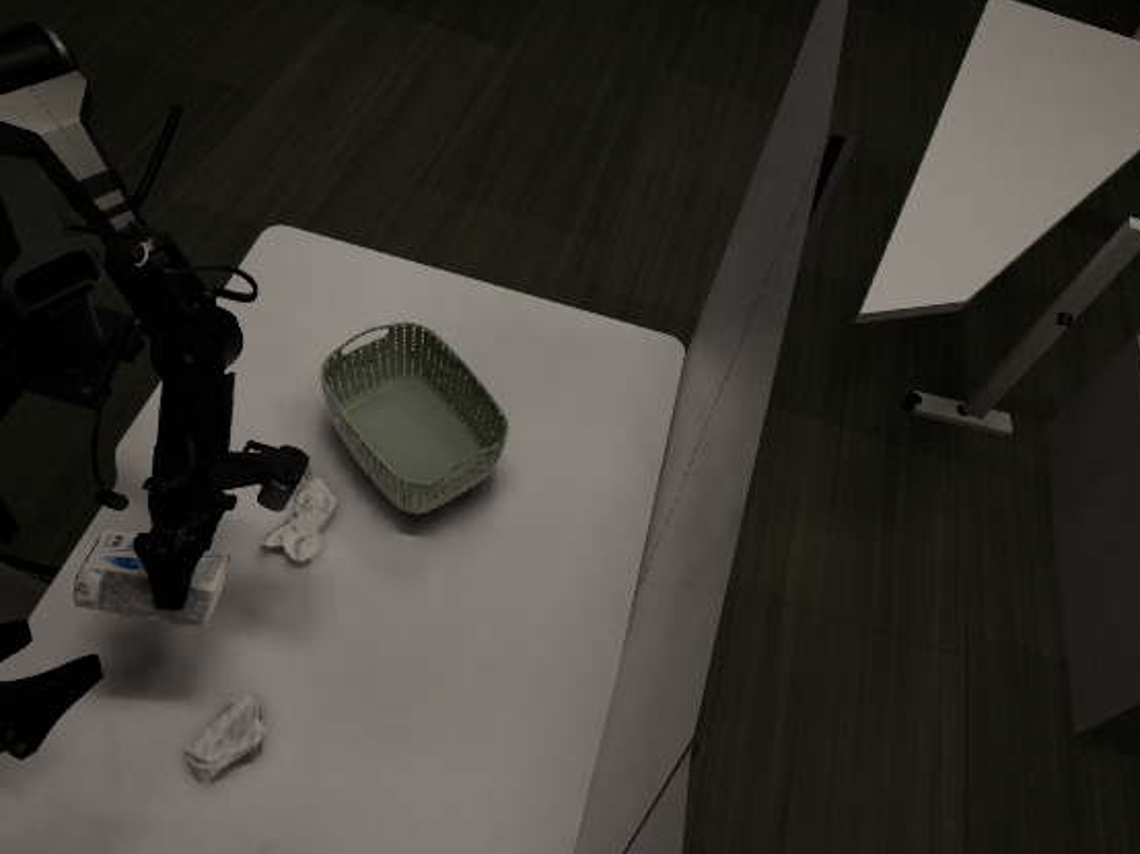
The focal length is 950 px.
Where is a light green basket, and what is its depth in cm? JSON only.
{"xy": [394, 447], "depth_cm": 112.7}
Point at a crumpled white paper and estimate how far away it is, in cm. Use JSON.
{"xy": [293, 540], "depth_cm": 101.7}
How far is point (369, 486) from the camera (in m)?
1.09
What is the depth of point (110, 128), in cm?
236.3
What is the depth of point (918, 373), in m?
2.46
